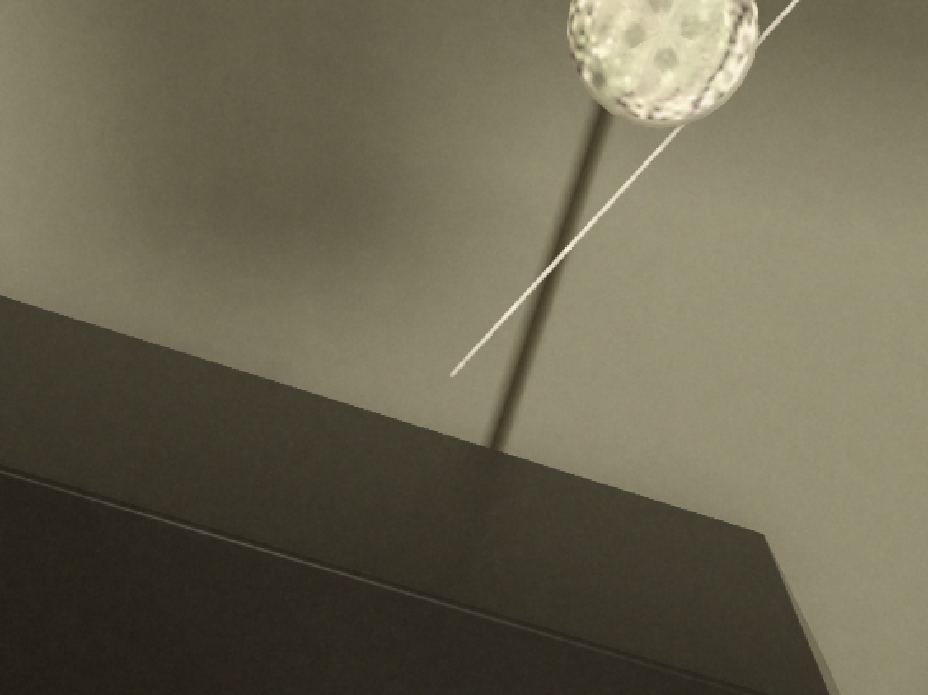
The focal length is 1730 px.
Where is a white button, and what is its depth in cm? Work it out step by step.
Pixel: (679, 68)
Endpoints: (567, 37), (758, 37)
Size in pixels = 758 - 567 = 191 px
Actual size ≈ 1.1 cm
Distance = focal length · actual size / size in pixels = 1730 · 1.1 / 191 = 10.0 cm
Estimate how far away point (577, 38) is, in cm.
10.1
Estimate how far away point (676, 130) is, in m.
0.104
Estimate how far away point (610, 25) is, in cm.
10.2
